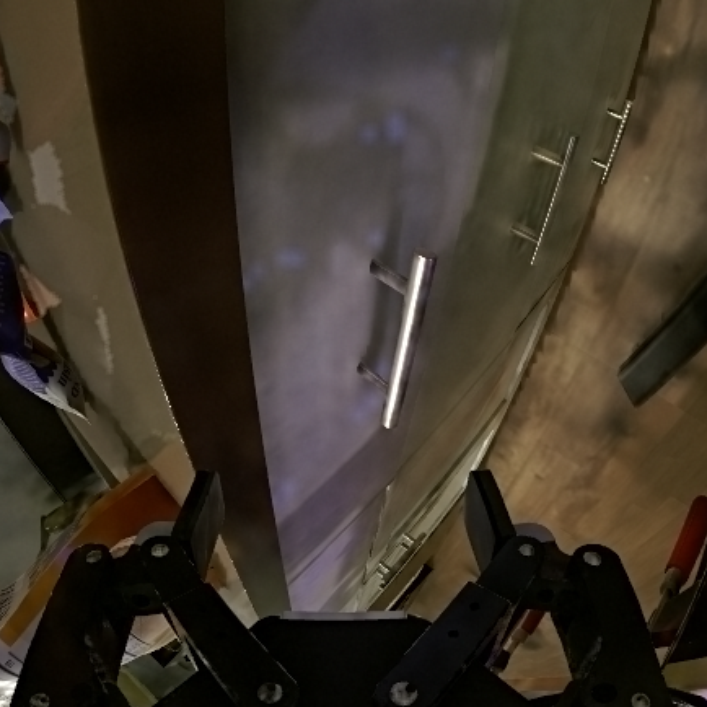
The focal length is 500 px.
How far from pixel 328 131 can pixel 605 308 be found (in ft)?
3.297

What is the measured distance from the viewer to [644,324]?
0.952m

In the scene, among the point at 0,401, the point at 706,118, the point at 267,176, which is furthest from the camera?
the point at 0,401

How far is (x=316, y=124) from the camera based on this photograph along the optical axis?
16.0 centimetres

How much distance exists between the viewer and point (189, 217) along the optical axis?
0.130m

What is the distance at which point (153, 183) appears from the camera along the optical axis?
0.114 m

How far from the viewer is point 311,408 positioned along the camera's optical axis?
0.916 feet

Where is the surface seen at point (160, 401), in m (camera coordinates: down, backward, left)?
(0.018, -0.172, 0.070)

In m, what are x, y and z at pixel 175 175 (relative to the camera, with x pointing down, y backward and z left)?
(-0.046, -0.118, 0.046)

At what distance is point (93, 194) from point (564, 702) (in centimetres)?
16.5

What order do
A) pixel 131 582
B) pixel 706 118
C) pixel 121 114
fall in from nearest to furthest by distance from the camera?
pixel 121 114 < pixel 131 582 < pixel 706 118

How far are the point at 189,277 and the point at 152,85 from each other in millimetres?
60

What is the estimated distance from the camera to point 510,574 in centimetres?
11.5

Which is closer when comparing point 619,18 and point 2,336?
point 2,336

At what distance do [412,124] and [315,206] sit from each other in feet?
0.211

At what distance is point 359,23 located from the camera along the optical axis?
0.145 m

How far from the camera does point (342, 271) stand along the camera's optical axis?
227 millimetres

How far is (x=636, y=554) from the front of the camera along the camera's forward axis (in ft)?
4.363

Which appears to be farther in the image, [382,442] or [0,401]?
[0,401]

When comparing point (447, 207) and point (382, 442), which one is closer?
point (447, 207)

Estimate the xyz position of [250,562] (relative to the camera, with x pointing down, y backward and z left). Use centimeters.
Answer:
(14.1, -31.0, 6.8)

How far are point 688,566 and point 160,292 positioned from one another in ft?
1.181

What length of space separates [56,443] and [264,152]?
0.959 m
